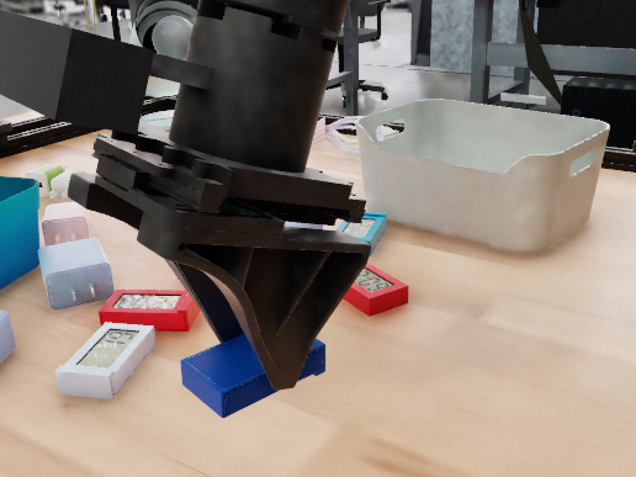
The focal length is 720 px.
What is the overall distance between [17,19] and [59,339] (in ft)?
0.988

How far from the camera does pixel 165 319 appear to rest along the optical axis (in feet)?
1.560

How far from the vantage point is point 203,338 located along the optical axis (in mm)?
471

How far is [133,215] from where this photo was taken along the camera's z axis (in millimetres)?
298

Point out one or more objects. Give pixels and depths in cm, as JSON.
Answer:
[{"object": "white timer", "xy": [122, 343], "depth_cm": 44.3}, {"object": "dark blue block", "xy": [218, 372], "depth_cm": 32.3}, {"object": "grey bin", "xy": [542, 187], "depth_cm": 54.1}]

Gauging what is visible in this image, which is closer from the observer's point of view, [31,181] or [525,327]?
[525,327]

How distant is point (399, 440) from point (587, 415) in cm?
10.2

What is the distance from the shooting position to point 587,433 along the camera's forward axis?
1.212ft

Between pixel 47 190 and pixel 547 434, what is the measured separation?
56.0cm

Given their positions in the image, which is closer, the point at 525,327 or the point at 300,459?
the point at 300,459

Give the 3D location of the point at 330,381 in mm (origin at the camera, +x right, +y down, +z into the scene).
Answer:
(8, 83, 420)

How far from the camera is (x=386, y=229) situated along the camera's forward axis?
63.0 centimetres

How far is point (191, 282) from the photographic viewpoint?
0.325 metres

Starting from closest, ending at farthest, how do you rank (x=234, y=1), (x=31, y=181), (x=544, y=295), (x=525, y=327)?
(x=234, y=1)
(x=525, y=327)
(x=544, y=295)
(x=31, y=181)

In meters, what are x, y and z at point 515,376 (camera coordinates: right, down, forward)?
(0.115, 0.080, 0.418)

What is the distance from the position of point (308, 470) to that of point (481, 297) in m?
0.211

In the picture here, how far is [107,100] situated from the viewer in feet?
0.669

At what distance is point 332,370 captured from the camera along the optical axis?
1.414 feet
